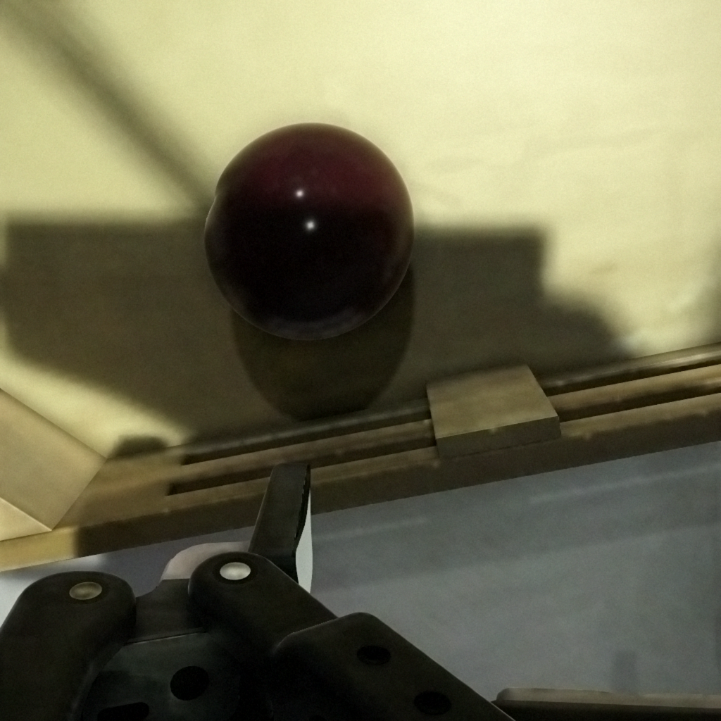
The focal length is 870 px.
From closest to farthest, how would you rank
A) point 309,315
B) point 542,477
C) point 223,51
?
point 309,315, point 223,51, point 542,477

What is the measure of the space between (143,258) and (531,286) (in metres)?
0.112

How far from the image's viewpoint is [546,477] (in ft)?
0.885

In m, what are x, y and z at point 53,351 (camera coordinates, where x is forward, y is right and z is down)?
(0.256, -0.091, -0.003)

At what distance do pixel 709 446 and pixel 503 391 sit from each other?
3.06 inches

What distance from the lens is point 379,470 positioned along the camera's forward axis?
21.4 cm

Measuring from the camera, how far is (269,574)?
0.372ft

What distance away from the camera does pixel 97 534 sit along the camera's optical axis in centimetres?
21.9

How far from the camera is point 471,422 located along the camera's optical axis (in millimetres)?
216

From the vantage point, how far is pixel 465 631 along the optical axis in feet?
0.936

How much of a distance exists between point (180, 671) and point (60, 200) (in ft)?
0.560

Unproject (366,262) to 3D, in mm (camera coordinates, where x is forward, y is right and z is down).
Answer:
(202, 1, -23)

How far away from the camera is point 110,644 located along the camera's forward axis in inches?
4.03

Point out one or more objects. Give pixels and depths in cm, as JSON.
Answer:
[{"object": "dark purple fruit", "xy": [315, 198], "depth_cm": 19.5}]

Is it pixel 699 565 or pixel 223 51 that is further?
pixel 699 565

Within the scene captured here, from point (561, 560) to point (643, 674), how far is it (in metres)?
0.051

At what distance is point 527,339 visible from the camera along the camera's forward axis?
25.3cm

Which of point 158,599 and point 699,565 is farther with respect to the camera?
point 699,565
